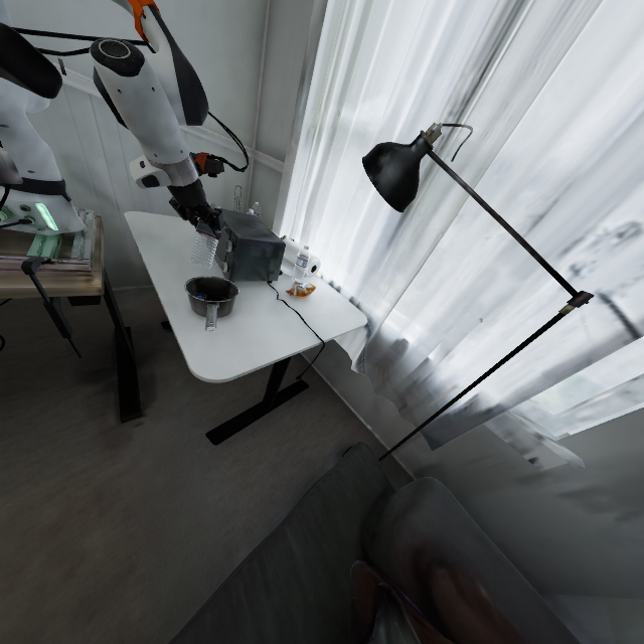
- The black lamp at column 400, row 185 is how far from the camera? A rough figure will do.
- 52 cm
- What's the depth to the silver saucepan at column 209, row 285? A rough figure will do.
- 68 cm
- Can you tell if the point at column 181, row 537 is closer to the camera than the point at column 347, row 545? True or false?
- false
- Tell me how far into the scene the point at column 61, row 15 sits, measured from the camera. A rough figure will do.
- 81 cm
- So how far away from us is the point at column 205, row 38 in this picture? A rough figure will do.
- 107 cm
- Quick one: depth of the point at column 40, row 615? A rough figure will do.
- 55 cm
